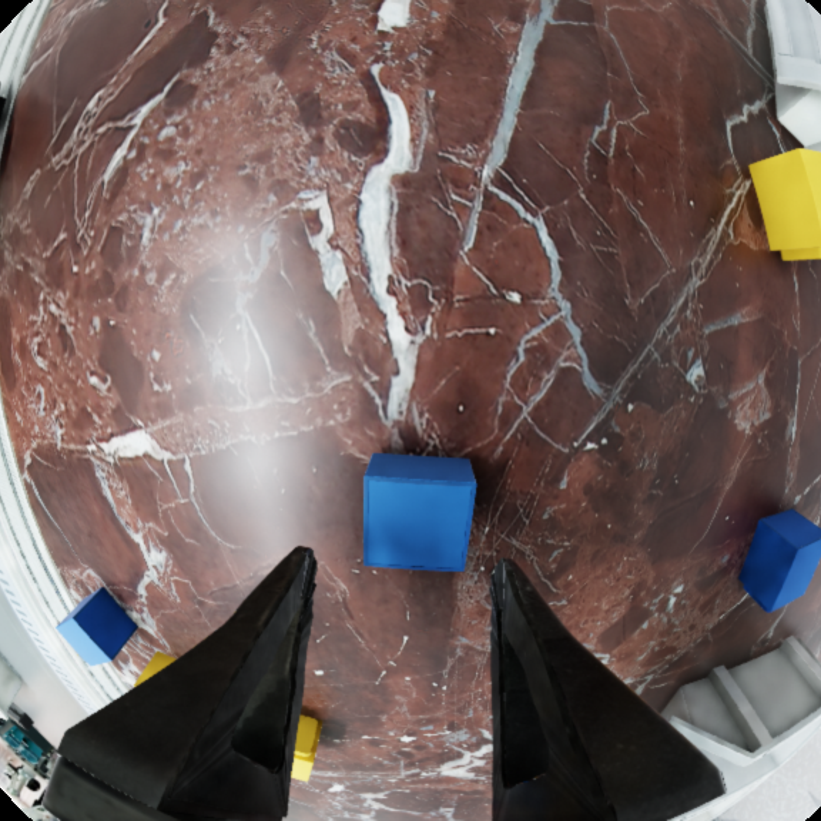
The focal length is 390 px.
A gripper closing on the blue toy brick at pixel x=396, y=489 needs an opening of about 32 millimeters.
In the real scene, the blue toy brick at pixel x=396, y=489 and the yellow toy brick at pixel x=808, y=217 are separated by 182 millimeters, point to point.
